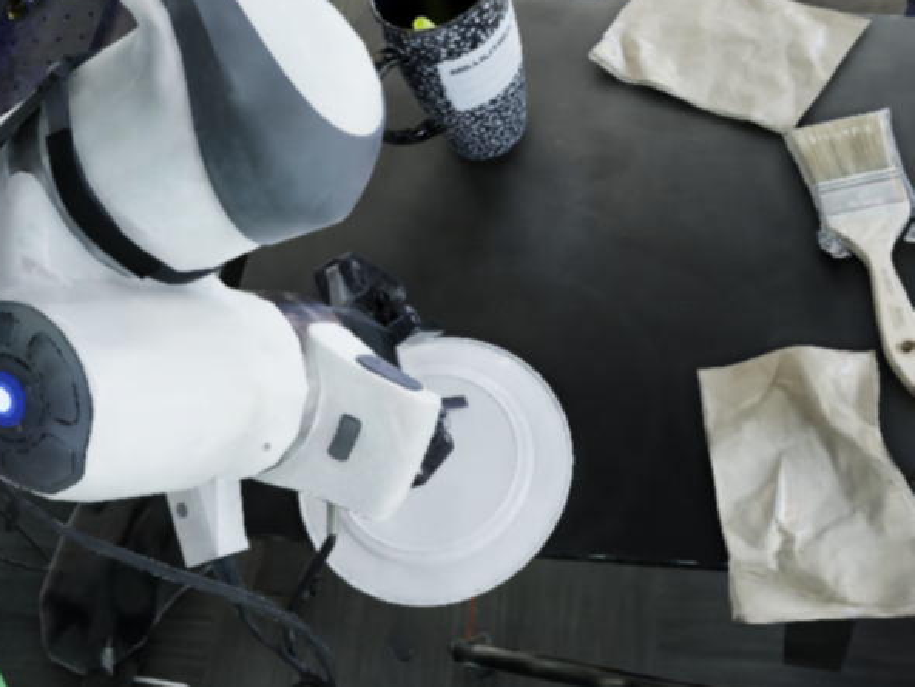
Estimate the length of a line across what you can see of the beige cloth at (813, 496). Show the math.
Actual size ≈ 15.8 cm
Edge pixels: (793, 347), (831, 618)
Size in the image = √((831 − 793)² + (618 − 347)²) = 274 px
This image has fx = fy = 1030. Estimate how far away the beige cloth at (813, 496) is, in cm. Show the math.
Depth = focal length × actual size ÷ size in the image = 1030 × 15.8 ÷ 274 = 59.4 cm
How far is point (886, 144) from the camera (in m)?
0.66
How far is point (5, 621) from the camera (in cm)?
162.0
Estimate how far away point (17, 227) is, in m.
0.39
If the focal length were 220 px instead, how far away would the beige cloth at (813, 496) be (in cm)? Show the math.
Depth = focal length × actual size ÷ size in the image = 220 × 15.8 ÷ 274 = 12.7 cm
